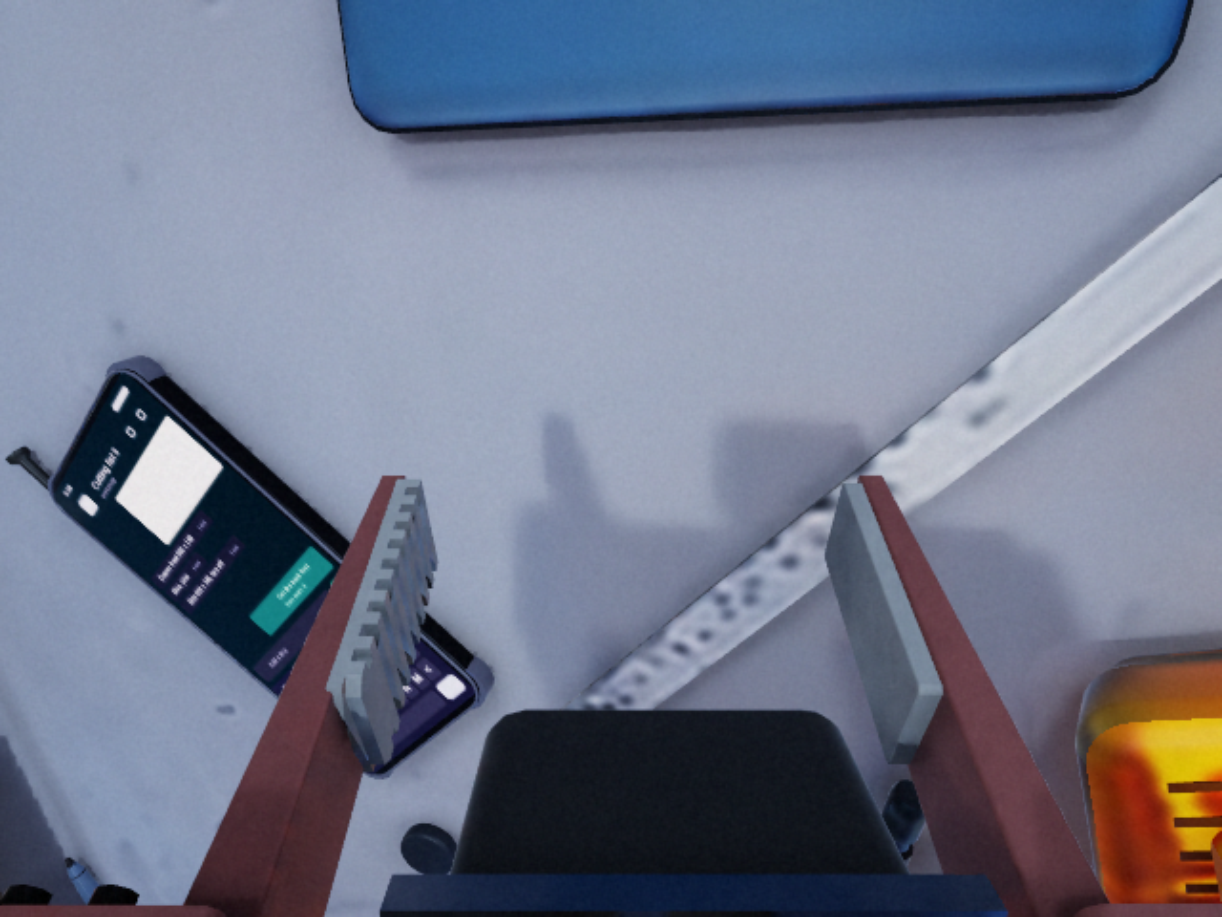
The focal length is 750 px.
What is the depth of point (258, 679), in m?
0.28
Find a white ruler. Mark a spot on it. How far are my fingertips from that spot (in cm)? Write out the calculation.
Where the fingertips would meet: pixel (631, 520), depth ≈ 13.2 cm
White ruler: pixel (1026, 379), depth ≈ 17.6 cm
Ahead = object depth − fingertip depth = 17.6 − 13.2 = 4.4 cm
Right of the fingertips ≈ 9.4 cm
Down from the fingertips ≈ -2.9 cm
Distance = √(ahead² + right² + down²) = √(4.4² + 9.4² + (-2.9)²) = 10.8 cm
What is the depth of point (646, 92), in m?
0.16
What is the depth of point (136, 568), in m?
0.27
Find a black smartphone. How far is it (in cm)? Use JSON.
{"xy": [147, 463], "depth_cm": 24.9}
